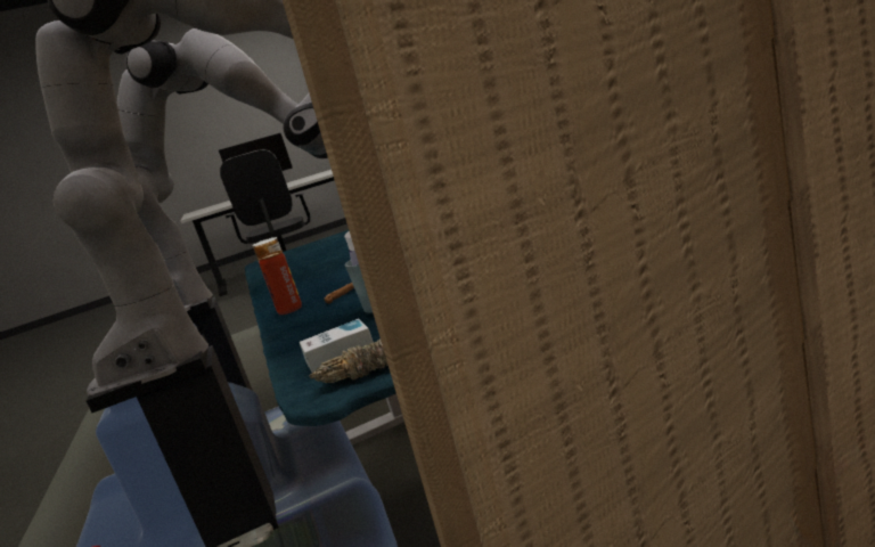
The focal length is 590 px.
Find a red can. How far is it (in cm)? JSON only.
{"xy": [288, 300], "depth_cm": 131.4}
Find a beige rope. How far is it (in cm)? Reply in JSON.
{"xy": [365, 356], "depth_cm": 86.3}
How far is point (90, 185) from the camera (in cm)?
96.4
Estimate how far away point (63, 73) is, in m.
0.978
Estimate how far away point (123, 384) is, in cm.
107.3
